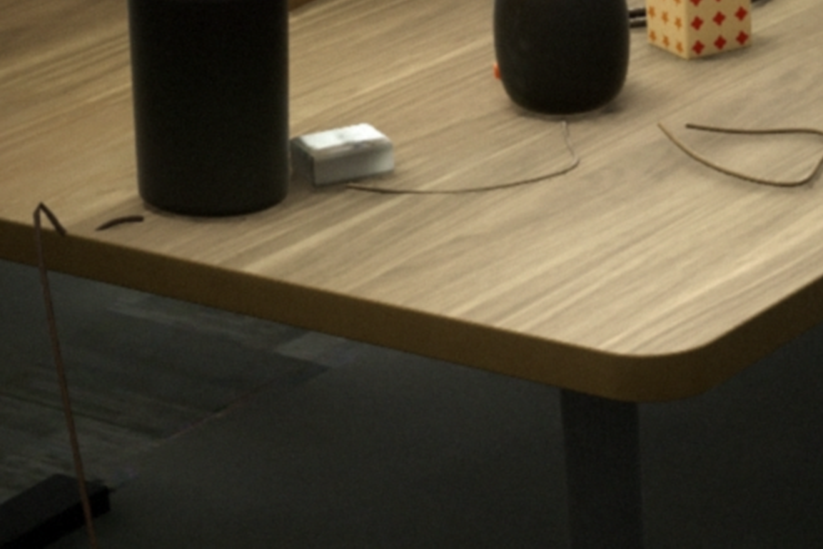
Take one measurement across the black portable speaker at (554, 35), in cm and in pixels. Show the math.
Real span ~ 9.5 cm
Opposite edges: (494, 35), (630, 35)
Span in pixels = 630 - 494 = 136 px
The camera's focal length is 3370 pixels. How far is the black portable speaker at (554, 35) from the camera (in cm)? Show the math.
Depth = focal length * real span / span in pixels = 3370 * 9.5 / 136 = 235.4 cm
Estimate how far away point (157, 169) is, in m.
2.19
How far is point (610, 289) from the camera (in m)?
2.03
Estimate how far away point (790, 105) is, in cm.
235.1
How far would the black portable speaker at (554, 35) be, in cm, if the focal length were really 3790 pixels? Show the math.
Depth = focal length * real span / span in pixels = 3790 * 9.5 / 136 = 264.7 cm
